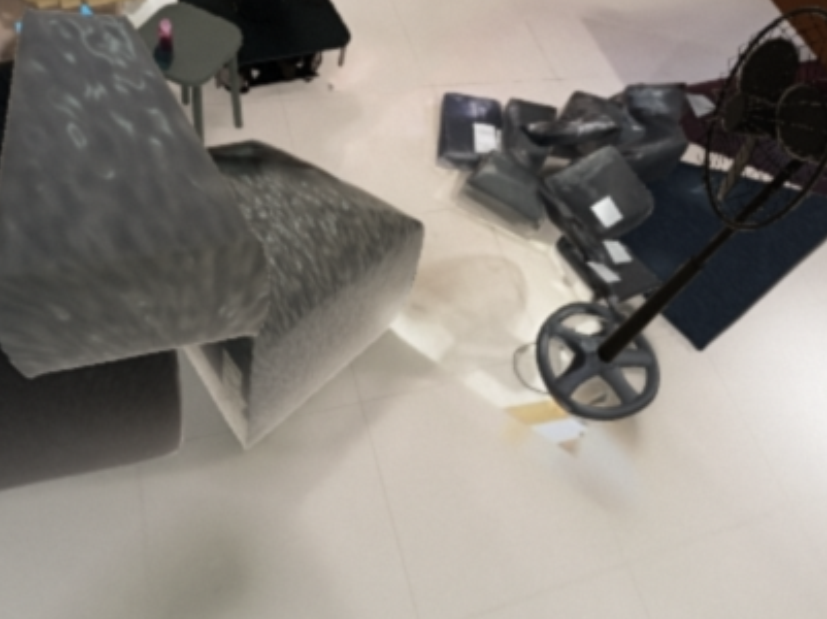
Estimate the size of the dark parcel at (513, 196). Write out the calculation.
Real size ≈ 26.3 cm
Endpoints: (470, 175), (538, 209)
Size in the image = √((538 - 470)² + (209 - 175)²) = 76 px
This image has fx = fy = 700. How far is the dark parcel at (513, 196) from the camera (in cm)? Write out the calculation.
Depth = focal length · real size / size in the image = 700 · 26.3 / 76 = 242.2 cm
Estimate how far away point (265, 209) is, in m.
1.534
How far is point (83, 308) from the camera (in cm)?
94.1
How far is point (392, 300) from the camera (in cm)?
186.6
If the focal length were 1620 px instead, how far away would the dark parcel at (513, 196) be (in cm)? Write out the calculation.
Depth = focal length · real size / size in the image = 1620 · 26.3 / 76 = 560.6 cm
